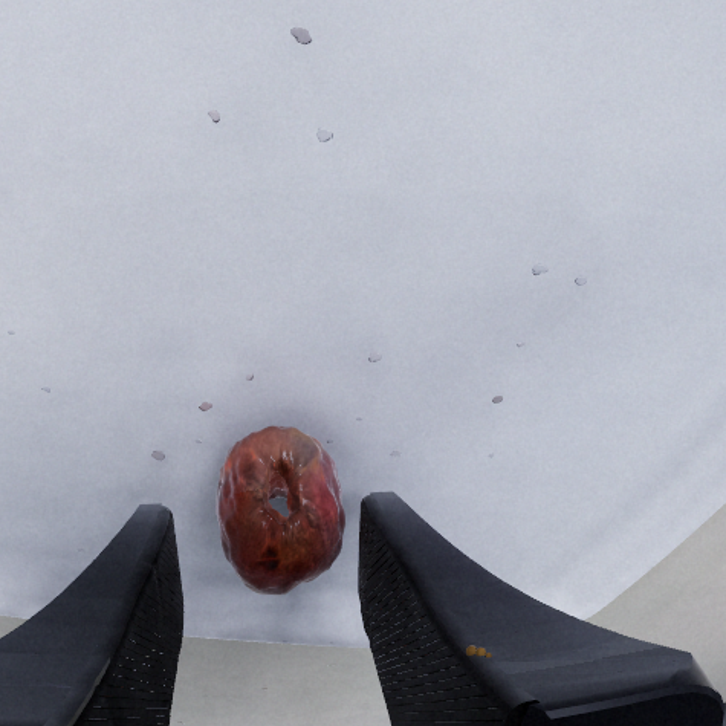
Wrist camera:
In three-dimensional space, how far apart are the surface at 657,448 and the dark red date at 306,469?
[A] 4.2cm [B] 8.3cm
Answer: B
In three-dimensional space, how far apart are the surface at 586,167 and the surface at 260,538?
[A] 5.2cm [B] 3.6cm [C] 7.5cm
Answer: C
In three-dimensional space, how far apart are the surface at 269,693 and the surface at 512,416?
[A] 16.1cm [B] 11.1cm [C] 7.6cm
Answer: A
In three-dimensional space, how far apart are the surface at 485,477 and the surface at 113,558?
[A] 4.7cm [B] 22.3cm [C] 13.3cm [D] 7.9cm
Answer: D
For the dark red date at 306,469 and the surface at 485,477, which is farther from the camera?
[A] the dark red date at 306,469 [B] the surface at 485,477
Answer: B
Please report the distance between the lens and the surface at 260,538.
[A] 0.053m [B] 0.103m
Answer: B
